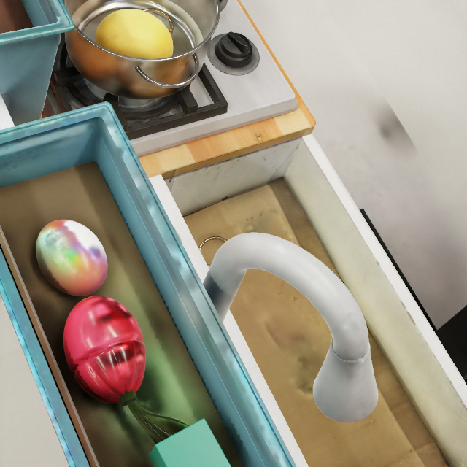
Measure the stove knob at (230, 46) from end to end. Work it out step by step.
Real span ≈ 3.5 cm
Endpoints: (221, 37), (248, 64)
Span in the image = √((248 − 221)² + (64 − 37)²) = 38 px
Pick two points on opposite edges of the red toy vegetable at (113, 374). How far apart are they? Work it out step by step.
Real span ≈ 3.7 cm
Endpoints: (84, 390), (145, 358)
Span in the image = √((145 − 84)² + (390 − 358)²) = 69 px
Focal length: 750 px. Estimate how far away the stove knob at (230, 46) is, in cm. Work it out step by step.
Distance from the camera = focal length × real span / span in the image = 750 × 3.5 / 38 = 69.1 cm
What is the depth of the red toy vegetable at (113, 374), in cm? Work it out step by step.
Distance from the camera = focal length × real span / span in the image = 750 × 3.7 / 69 = 40.2 cm
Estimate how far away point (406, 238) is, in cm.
136.1
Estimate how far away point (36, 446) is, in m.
1.068
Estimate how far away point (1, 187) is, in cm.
46.3
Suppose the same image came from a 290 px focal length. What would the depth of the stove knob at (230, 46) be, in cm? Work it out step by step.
Distance from the camera = focal length × real span / span in the image = 290 × 3.5 / 38 = 26.7 cm
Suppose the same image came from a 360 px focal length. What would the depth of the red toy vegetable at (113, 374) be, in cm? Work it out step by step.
Distance from the camera = focal length × real span / span in the image = 360 × 3.7 / 69 = 19.3 cm
